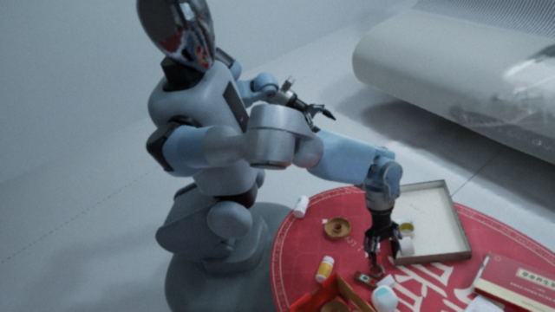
**Estimate the true distance between the white rounded container near (382,297) and the yellow label pill bottle near (325,263). Measure in cm.**
20.0 centimetres

**How do the white rounded container near (382,297) and the brown ring dish near (329,232) compare, which is closer to the camera?**
the white rounded container

**Compare the depth of point (225,275) and the yellow label pill bottle near (325,263). Which is farther?**
point (225,275)

**Point (242,132) — depth, in cm?**
118.5 centimetres

**Judging from the image, how far is the brown ring dish near (329,232) from point (242,132), in cm?**
44.5 centimetres

**Determine whether point (264,308) is located at a distance greater than 320 centimetres from the camera. Write 1 for yes and 0 for no.**
0

**How far is point (381,291) from where the picture was taken, in cm?**
109.6 centimetres

**Which of point (174,68) or point (178,292) is the shorter distance from the camera?**
point (174,68)

